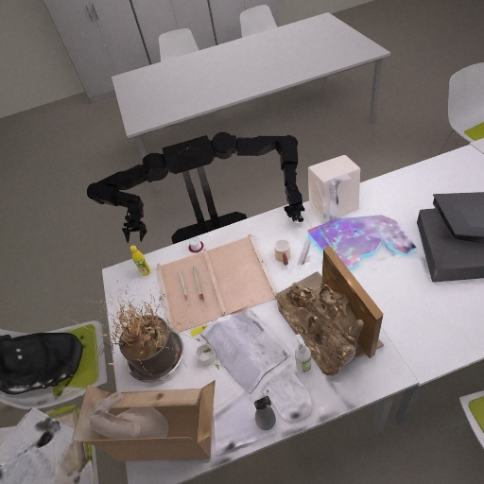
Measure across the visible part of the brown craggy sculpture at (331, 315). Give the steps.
Real size ≈ 47.7 cm
Edges: (303, 279), (362, 355)
Size in pixels = √((362 − 303)² + (355 − 279)²) = 96 px
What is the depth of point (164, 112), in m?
3.45
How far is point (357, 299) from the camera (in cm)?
158.9
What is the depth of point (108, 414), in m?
1.46
